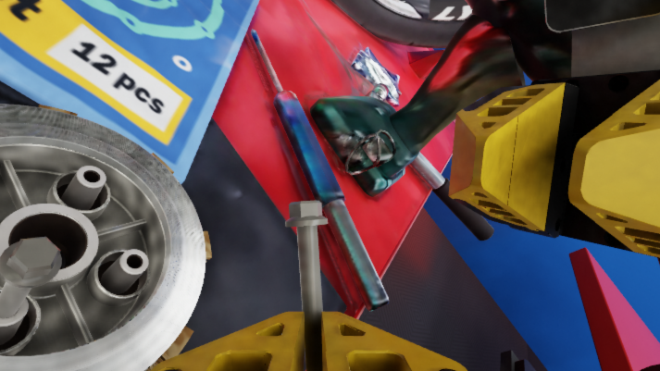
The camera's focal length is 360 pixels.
**Find the distance between the packet at (373, 68) and the camera.**
approx. 54.4 cm

**Compare the depth of the long silver bolt at (306, 241) and pixel (216, 73); which is closer to the camera?**
the long silver bolt at (306, 241)

**What's the depth of the blue handled screwdriver at (292, 108) in this frame?**
approx. 30.2 cm

**Camera-to-pixel (97, 235) range?**
approx. 13.1 cm

**If you measured from the camera, would pixel (334, 328) or pixel (118, 58) be closer?**
pixel (334, 328)

**Report the point-to-point distance between the packet at (373, 68) and the blue handled screwdriver at (292, 108).**
approx. 28.4 cm

